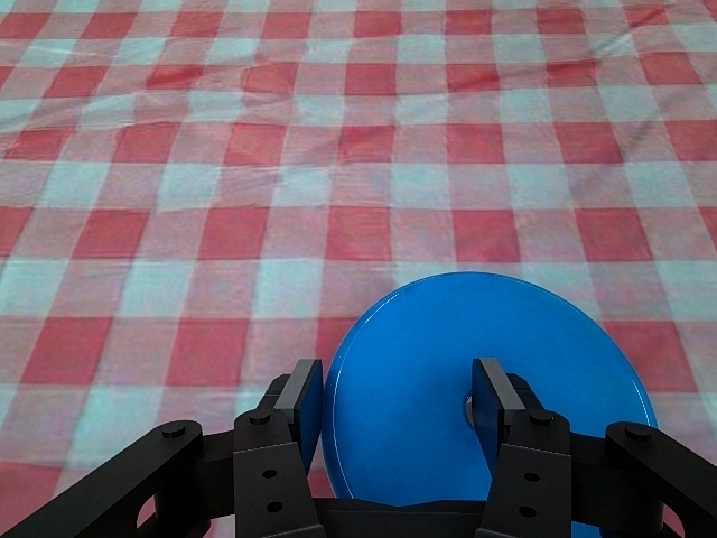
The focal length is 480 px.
Which is further into the scene, the spot at pixel (x=234, y=391) or the spot at pixel (x=678, y=77)? Answer: The spot at pixel (x=678, y=77).
Which is further into the scene, the spot at pixel (x=573, y=398) or the spot at pixel (x=245, y=360)? Answer: The spot at pixel (x=245, y=360).
Which is further into the scene, the spot at pixel (x=342, y=27) or the spot at pixel (x=695, y=432)? Answer: The spot at pixel (x=342, y=27).
Camera distance of the spot at pixel (x=371, y=484) (centimeters)? Answer: Approximately 14.2 centimetres.
Between the spot at pixel (x=234, y=391) and the spot at pixel (x=573, y=398), what's the distance (centimeters)? Answer: Approximately 12.7 centimetres.
Based on this photo, what's the distance between the spot at pixel (x=371, y=484) and the spot at pixel (x=245, y=360) (centimeters)? Answer: Approximately 8.5 centimetres.
